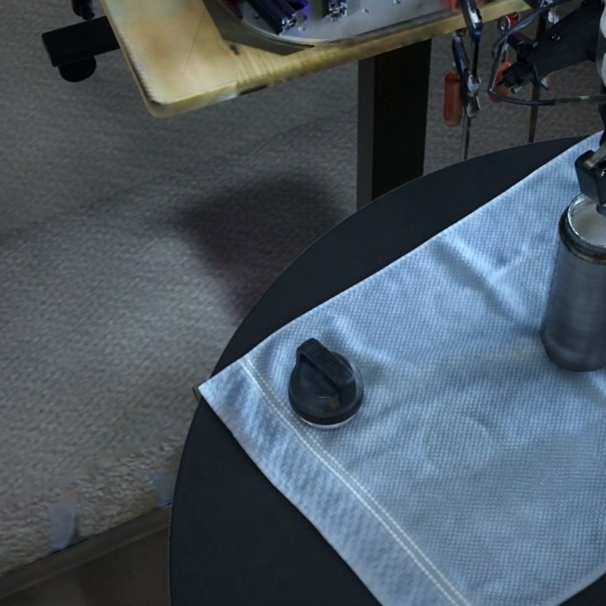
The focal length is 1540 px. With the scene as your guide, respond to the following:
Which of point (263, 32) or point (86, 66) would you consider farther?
point (86, 66)

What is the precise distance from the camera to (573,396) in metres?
1.611

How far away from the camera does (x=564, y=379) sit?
1.623 m

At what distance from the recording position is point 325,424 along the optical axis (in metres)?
1.574

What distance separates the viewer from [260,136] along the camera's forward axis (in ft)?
9.342

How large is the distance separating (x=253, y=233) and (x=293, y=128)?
10.18 inches

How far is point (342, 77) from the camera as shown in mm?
2932

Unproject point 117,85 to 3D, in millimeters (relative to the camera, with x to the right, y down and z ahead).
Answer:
(-353, -414, 2932)

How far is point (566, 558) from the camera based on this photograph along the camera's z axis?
1.502m

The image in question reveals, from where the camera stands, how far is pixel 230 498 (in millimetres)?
1551

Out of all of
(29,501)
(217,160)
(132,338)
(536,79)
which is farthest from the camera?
(217,160)

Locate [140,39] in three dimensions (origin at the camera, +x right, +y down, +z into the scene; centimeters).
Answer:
(-19.0, -30.9, 180.7)

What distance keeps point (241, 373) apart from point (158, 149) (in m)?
1.270

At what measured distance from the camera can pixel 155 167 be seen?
2809 mm

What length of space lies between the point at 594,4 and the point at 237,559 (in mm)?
630

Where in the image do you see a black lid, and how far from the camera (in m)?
(331, 381), 1.566 m

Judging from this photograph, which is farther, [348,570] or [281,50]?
[281,50]

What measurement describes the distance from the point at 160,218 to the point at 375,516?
130.0cm
